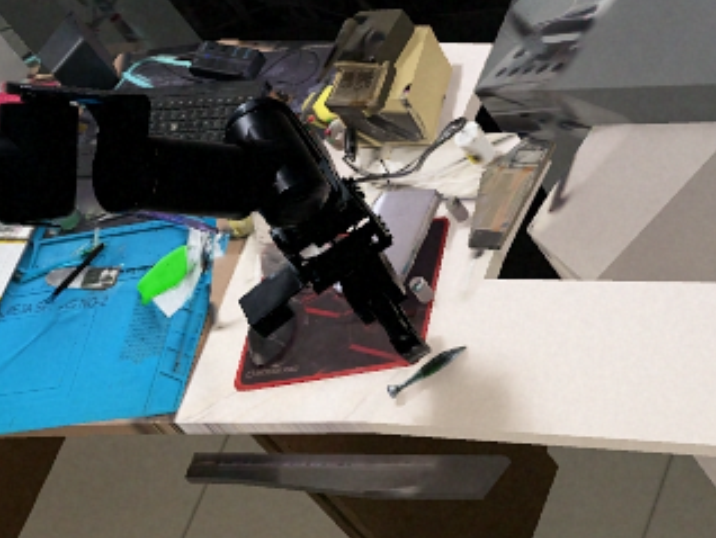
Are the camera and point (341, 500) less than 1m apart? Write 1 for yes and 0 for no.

0

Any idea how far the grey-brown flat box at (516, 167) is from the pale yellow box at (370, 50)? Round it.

0.2m.

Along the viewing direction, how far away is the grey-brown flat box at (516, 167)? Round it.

2.9m.

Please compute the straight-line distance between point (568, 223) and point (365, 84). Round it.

0.3m.

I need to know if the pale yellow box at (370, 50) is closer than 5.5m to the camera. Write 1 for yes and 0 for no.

1

